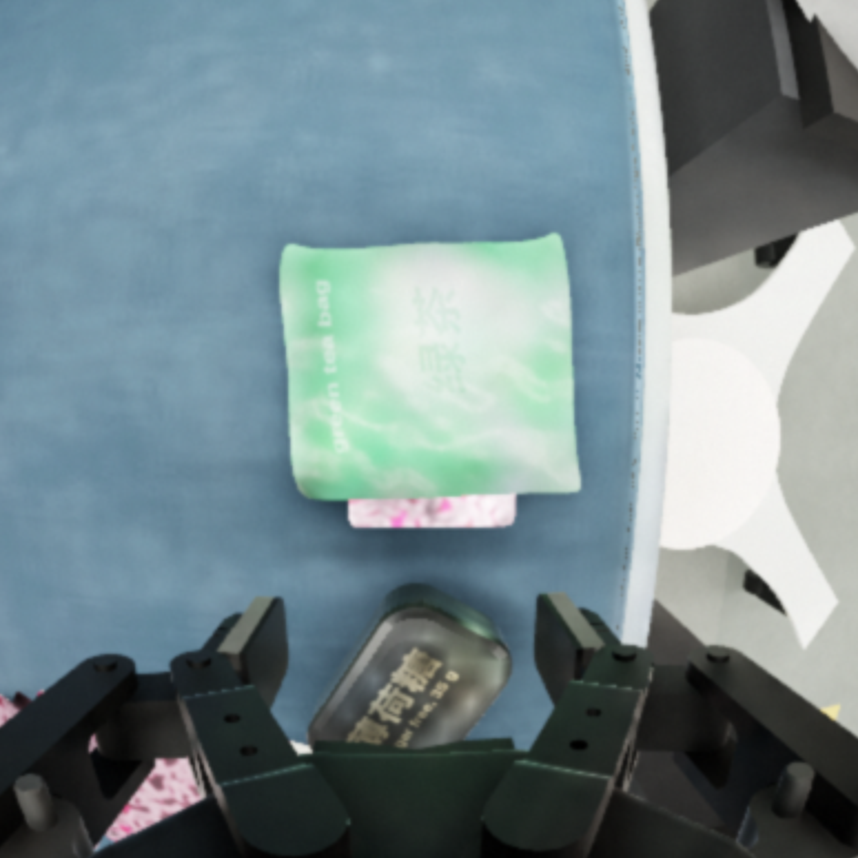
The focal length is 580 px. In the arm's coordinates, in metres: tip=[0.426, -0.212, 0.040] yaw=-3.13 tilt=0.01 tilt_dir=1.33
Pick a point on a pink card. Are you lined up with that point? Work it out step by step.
Pink card: at (435, 513)
Going straight down, the gripper lands at: (410, 569)
Offset right in the image: about 0.008 m
Offset up in the image: about 0.021 m
Image right, in the arm's axes = (cos(yaw), sin(yaw)) = (cos(-3.13), sin(-3.13)) = (-1.000, -0.012)
Image up, in the arm's axes = (-sin(yaw), cos(yaw)) = (0.012, -1.000)
Move = offset right * image right + offset up * image up = 0.008 * (-1.000, -0.012) + 0.021 * (0.012, -1.000) = (-0.008, -0.021) m
Target = tip + move = (0.426, -0.212) + (-0.008, -0.021) = (0.418, -0.233) m
Distance to move = sqrt((-0.008)^2 + (-0.021)^2) = 0.022 m
Lined up (within 0.02 m)? 0.022 >= 0.02, so no
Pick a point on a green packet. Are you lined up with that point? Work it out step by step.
Green packet: at (422, 349)
Going straight down, the gripper lands at: (410, 569)
Offset right in the image: about 0.004 m
Offset up in the image: about 0.076 m
Image right, in the arm's axes = (cos(yaw), sin(yaw)) = (cos(-3.13), sin(-3.13)) = (-1.000, -0.012)
Image up, in the arm's axes = (-sin(yaw), cos(yaw)) = (0.012, -1.000)
Move = offset right * image right + offset up * image up = 0.004 * (-1.000, -0.012) + 0.076 * (0.012, -1.000) = (-0.003, -0.076) m
Target = tip + move = (0.426, -0.212) + (-0.003, -0.076) = (0.423, -0.288) m
Distance to move = sqrt((-0.003)^2 + (-0.076)^2) = 0.076 m
Lined up (within 0.02 m)? 0.076 >= 0.02, so no
